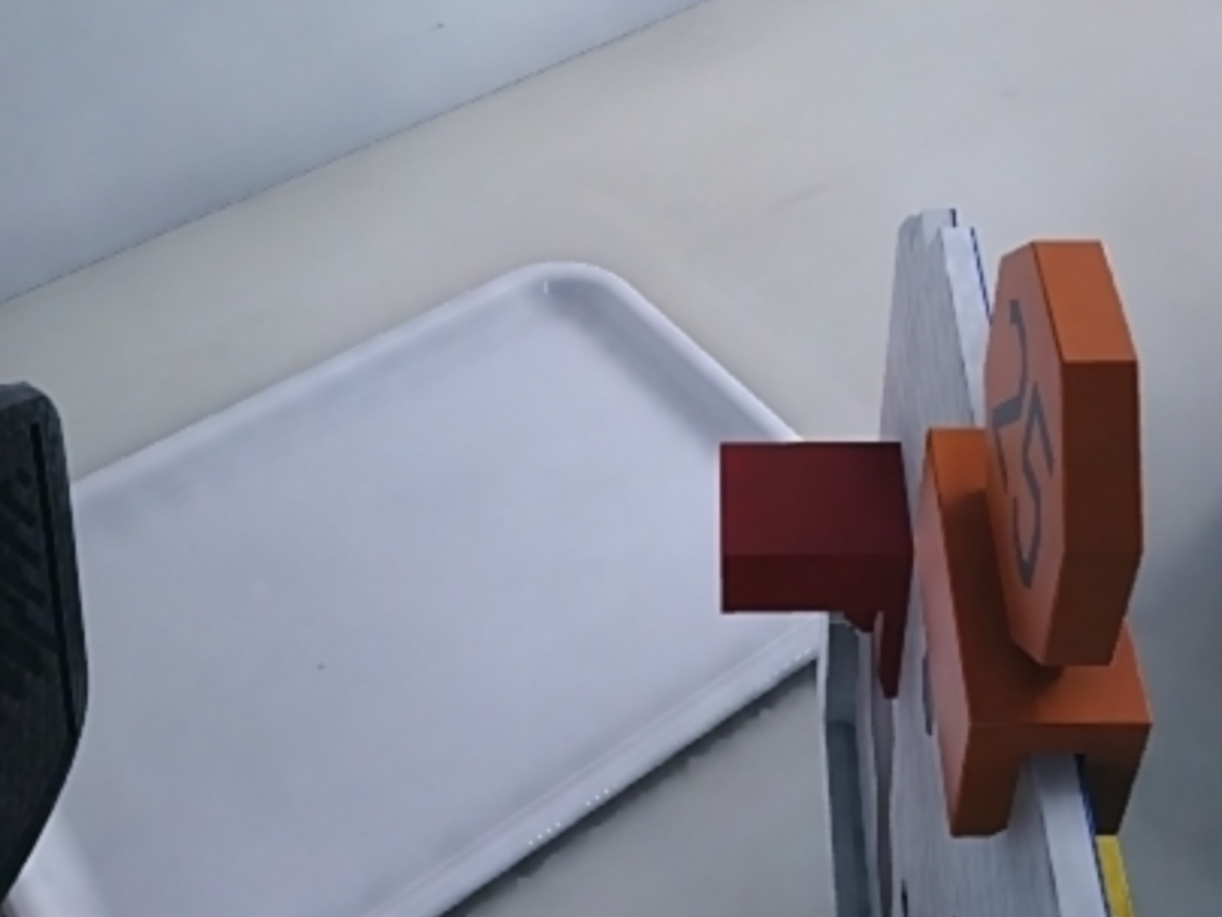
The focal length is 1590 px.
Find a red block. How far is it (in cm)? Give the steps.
Position in the image: (824, 540)
Endpoints: (720, 570), (913, 570)
Size in pixels = 913 - 720 = 193 px
Real size ≈ 3.0 cm
Distance from the camera = focal length * real size / size in pixels = 1590 * 3.0 / 193 = 24.7 cm
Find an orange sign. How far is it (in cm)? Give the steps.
Position in the image: (1042, 561)
Endpoints: (1019, 245), (1037, 753)
Size in pixels = sqrt((1037 - 1019)^2 + (753 - 245)^2) = 508 px
Real size ≈ 5.0 cm
Distance from the camera = focal length * real size / size in pixels = 1590 * 5.0 / 508 = 15.6 cm
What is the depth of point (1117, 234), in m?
0.62
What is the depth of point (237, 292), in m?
0.60
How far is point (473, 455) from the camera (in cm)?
52.8
